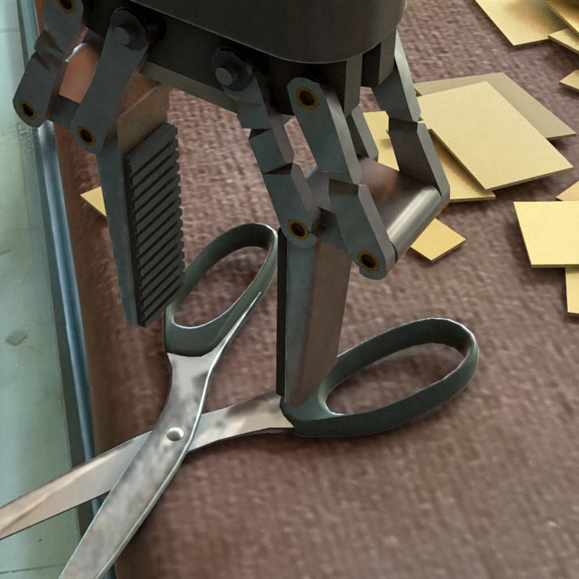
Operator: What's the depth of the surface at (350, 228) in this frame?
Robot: 31.3 centimetres.
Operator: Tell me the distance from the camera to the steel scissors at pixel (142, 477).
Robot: 39.5 centimetres.
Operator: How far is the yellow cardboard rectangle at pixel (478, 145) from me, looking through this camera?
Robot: 52.4 centimetres.
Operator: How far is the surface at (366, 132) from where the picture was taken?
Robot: 33.4 centimetres.
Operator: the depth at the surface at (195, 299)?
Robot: 46.4 centimetres.
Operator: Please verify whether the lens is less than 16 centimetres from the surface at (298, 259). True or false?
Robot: False.
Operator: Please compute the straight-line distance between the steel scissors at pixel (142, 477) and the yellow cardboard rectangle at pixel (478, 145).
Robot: 20.5 centimetres.
